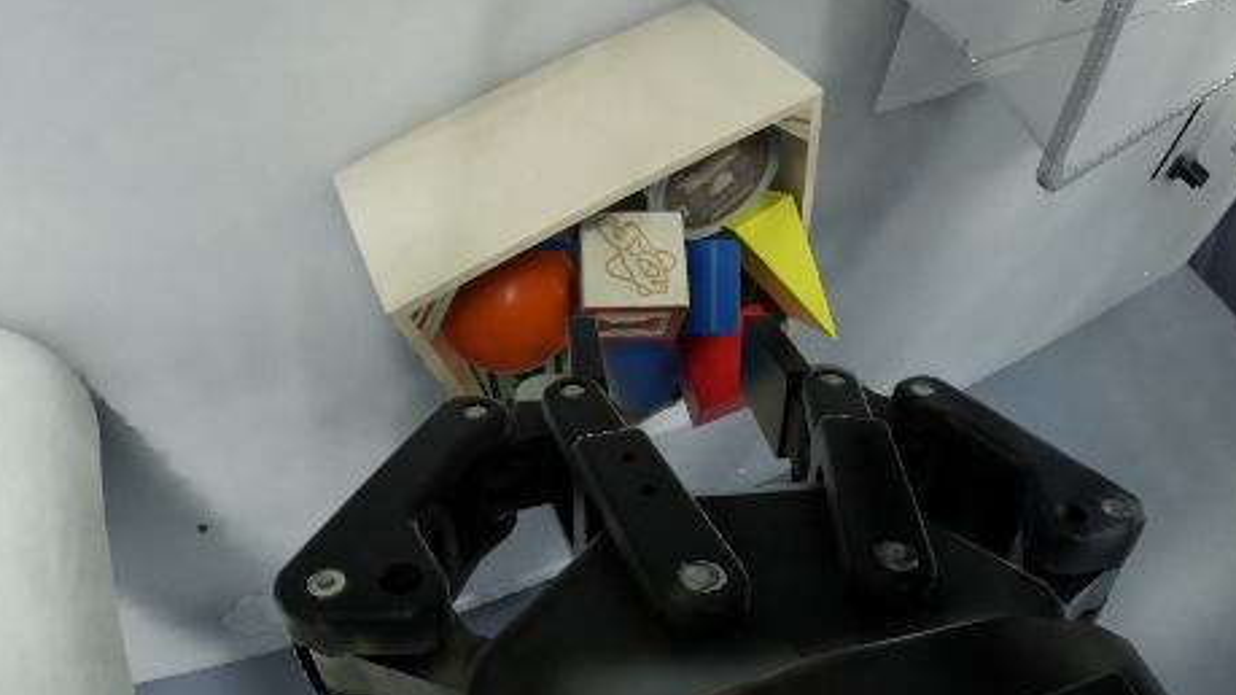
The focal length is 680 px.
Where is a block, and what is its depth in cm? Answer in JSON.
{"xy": [623, 300], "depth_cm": 18.7}
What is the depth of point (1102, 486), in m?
0.09
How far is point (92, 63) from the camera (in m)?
0.13
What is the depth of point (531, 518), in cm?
42.7
